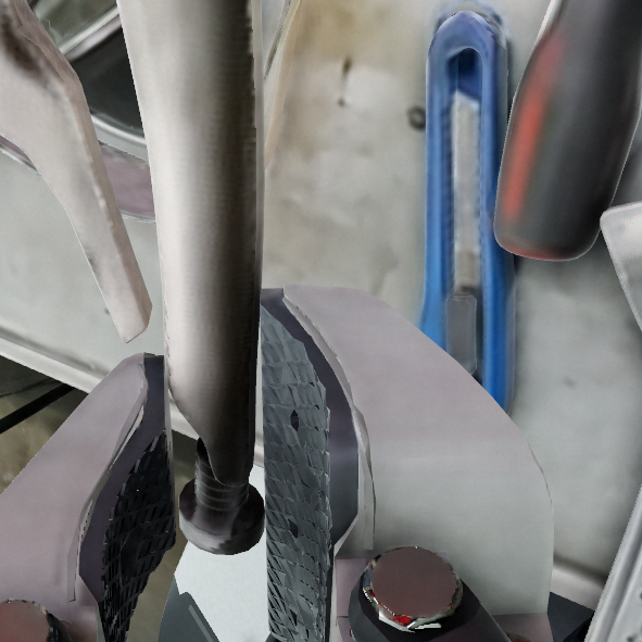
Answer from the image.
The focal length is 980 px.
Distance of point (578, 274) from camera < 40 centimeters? Yes.
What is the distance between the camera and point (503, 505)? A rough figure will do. Point (503, 505) has a depth from the camera of 9 centimeters.
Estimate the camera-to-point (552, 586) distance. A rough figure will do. Point (552, 586) has a depth from the camera of 35 centimeters.
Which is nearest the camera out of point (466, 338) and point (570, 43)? In the depth comparison of point (466, 338) and point (570, 43), the closer one is point (570, 43).
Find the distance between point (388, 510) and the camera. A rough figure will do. Point (388, 510) has a depth from the camera of 8 centimeters.
